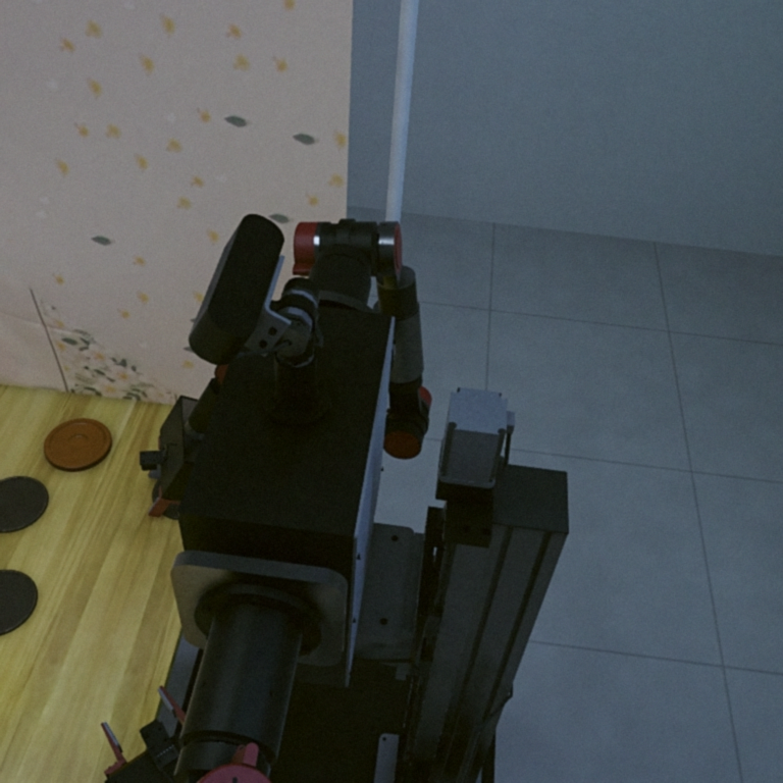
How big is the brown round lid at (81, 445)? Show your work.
Real size: about 11.2 cm
Opposite edges: (44, 445), (111, 445)
Size in pixels = 111 - 44 = 67 px
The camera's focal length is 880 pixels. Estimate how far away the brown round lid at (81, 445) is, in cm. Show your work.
Distance = focal length * real size / size in pixels = 880 * 11.2 / 67 = 147.1 cm
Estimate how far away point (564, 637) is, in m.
2.138
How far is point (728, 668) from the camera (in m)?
2.110
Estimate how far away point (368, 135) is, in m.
3.094
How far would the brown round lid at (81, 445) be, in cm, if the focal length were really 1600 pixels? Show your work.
Distance = focal length * real size / size in pixels = 1600 * 11.2 / 67 = 267.5 cm
